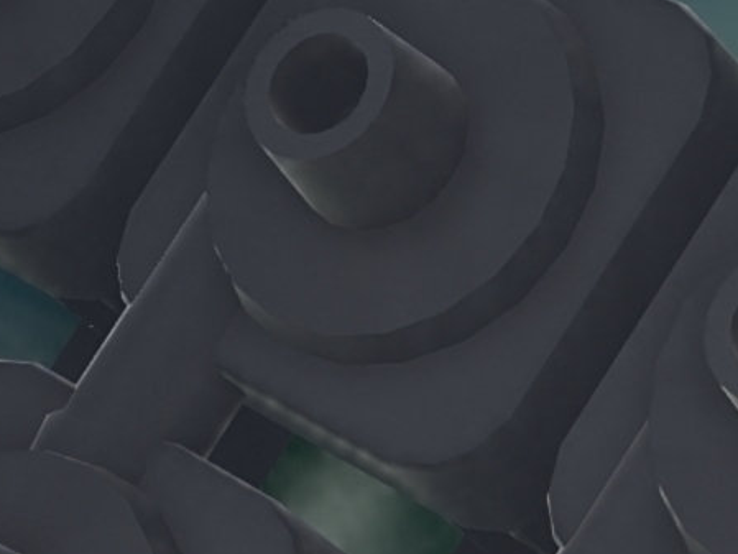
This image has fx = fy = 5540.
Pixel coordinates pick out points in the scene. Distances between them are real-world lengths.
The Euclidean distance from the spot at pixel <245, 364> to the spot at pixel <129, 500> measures 1.3 cm.
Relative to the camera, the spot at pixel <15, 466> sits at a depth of 40.7 cm.
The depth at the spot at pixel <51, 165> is 42.1 cm.
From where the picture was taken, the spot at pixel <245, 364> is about 40.5 cm away.
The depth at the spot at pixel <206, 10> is 42.1 cm.
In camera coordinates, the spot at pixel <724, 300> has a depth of 37.1 cm.
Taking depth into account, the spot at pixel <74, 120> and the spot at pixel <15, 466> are 3.0 cm apart.
